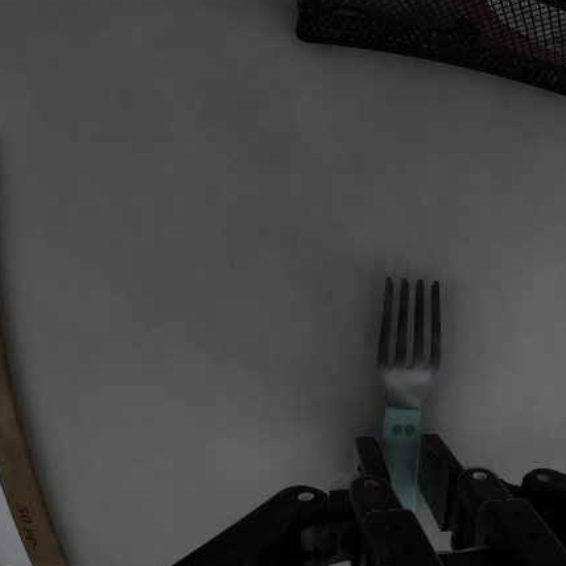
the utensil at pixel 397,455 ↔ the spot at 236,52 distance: 16.8cm
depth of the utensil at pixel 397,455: 15.2cm
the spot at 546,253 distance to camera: 16.4cm
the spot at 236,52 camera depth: 16.8cm
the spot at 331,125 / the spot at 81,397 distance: 15.1cm
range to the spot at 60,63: 17.3cm
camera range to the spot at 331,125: 16.7cm
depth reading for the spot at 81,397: 17.8cm
